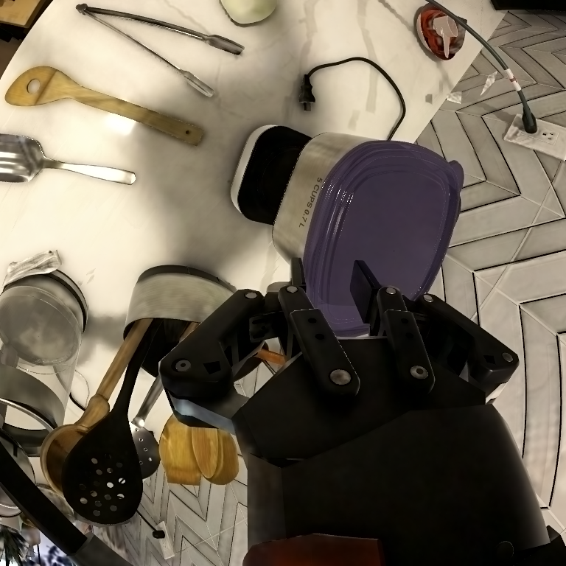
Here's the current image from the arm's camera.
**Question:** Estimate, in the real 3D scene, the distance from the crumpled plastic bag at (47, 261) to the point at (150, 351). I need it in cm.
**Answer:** ~20.8 centimetres

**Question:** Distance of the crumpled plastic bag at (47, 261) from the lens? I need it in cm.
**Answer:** Looks like 31.1 centimetres.

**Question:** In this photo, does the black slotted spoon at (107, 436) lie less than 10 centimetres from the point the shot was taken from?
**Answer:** no

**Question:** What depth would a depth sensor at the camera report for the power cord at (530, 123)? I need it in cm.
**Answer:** It's 27.5 centimetres away.

